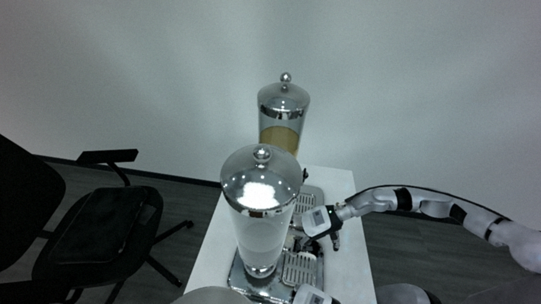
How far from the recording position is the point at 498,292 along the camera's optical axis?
0.386 metres

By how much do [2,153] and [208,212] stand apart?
3.471 ft

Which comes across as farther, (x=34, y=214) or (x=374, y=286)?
(x=374, y=286)

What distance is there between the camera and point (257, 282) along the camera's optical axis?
0.599m

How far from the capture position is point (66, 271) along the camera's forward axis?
31.76 inches

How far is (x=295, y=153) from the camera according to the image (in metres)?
0.540

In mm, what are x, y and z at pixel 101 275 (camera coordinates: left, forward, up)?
(714, 801, -520)

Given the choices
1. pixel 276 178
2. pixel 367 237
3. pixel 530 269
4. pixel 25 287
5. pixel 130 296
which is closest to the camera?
pixel 276 178

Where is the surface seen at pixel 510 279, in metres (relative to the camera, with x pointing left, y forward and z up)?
(-1.617, 1.280, -0.859)

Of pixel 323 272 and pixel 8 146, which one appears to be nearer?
pixel 323 272

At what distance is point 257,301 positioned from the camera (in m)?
0.581

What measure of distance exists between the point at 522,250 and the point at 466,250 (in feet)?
4.974

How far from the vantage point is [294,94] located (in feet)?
1.401

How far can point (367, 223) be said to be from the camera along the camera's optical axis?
4.938 ft

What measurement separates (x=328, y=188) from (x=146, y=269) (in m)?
1.269

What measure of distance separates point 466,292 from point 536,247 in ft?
4.490

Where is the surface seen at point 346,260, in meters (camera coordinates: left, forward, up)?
(-0.271, 0.674, -0.385)

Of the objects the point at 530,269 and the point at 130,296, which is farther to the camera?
the point at 130,296

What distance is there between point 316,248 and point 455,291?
128.5 cm

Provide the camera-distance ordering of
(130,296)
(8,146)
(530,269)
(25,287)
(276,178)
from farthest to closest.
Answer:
(130,296), (8,146), (25,287), (530,269), (276,178)

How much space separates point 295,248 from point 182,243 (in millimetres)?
1183

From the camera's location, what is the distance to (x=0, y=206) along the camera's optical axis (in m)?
0.724

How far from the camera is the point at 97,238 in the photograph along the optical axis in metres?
0.821
